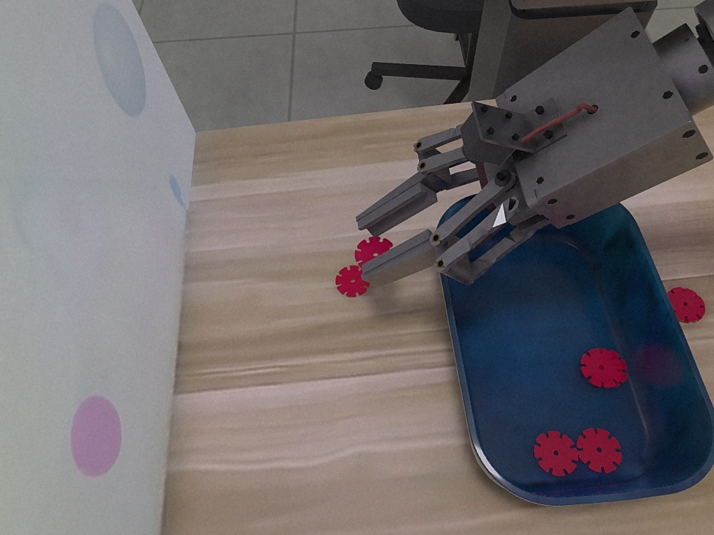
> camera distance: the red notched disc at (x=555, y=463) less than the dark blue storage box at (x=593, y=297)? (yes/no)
yes
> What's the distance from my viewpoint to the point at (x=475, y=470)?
37.9 cm
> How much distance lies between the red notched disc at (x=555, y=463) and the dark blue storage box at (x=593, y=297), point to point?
14.9 cm
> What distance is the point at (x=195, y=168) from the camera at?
53.8 cm
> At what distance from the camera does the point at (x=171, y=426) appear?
40.9 cm
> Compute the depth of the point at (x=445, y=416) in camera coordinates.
40.0 cm
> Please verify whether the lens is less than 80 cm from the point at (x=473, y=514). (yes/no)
yes
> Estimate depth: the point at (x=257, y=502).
37.8 cm
